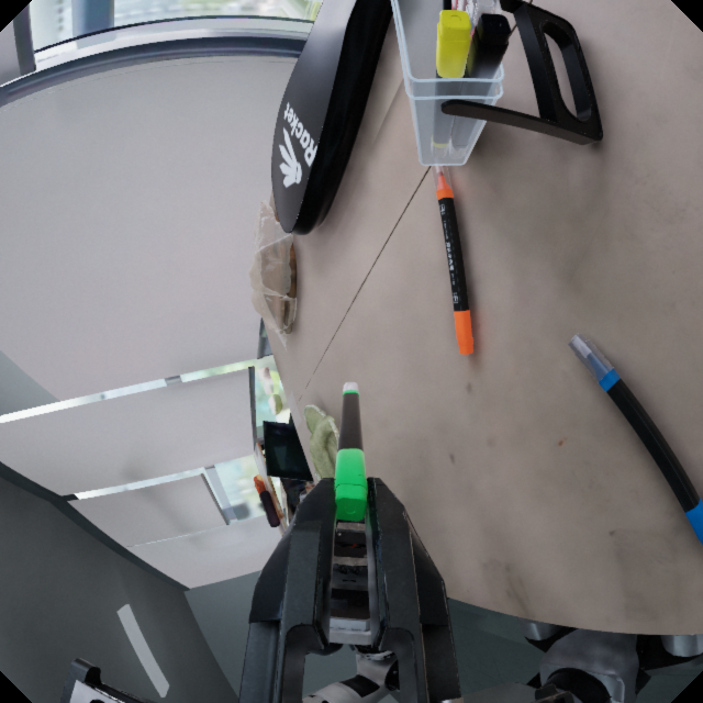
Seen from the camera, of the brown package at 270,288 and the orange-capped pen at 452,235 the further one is the brown package.
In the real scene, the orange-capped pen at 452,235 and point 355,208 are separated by 17.0 centimetres, point to point.
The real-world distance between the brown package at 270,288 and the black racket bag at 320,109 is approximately 33.2 centimetres.
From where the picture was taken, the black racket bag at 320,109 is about 28.4 centimetres away.
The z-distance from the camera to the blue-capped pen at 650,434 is 11.2 centimetres.
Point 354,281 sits 39.1 centimetres from the camera.
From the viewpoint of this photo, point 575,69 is 9.7 centimetres away.
